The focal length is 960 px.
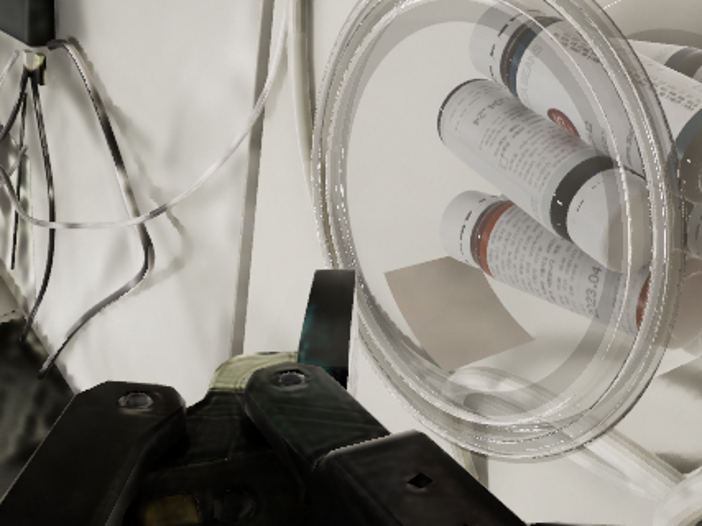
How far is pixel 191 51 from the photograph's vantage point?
1.645ft

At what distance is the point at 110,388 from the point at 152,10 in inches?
17.71

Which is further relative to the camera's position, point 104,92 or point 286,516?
point 104,92

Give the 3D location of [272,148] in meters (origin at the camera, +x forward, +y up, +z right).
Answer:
(0.451, 0.054, -0.037)

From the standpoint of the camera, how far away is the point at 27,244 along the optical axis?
832 mm

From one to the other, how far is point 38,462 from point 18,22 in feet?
2.025

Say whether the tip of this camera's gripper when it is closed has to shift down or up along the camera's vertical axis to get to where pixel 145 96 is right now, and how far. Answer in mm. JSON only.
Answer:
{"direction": "up", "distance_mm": 107}

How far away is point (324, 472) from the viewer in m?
0.100

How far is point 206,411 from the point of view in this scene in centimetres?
12.4

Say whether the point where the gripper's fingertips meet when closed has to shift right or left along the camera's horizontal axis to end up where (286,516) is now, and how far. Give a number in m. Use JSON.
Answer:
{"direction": "left", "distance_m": 0.043}

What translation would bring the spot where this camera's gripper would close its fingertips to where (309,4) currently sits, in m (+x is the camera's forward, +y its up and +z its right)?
(0.230, 0.117, -0.052)

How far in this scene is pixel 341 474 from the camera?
3.79 inches

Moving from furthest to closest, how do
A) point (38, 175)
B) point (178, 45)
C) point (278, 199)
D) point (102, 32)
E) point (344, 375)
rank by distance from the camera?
point (38, 175)
point (102, 32)
point (178, 45)
point (278, 199)
point (344, 375)

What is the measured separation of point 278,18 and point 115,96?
21.0 centimetres

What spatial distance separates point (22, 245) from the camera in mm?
846

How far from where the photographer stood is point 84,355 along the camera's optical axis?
0.757m

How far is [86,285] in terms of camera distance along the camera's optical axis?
2.362 ft

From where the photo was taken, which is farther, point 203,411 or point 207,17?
point 207,17

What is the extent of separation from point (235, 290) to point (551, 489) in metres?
0.230

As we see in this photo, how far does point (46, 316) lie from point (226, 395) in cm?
74.1

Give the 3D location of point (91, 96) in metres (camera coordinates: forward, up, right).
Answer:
(0.609, 0.106, -0.165)

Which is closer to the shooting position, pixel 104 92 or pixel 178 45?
pixel 178 45

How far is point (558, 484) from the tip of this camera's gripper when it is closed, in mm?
178

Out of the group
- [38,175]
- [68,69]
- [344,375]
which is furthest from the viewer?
[38,175]

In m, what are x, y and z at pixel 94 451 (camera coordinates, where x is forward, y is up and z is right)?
(0.105, -0.021, -0.028)

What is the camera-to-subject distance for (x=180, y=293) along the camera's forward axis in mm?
575

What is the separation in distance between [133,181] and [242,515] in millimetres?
504
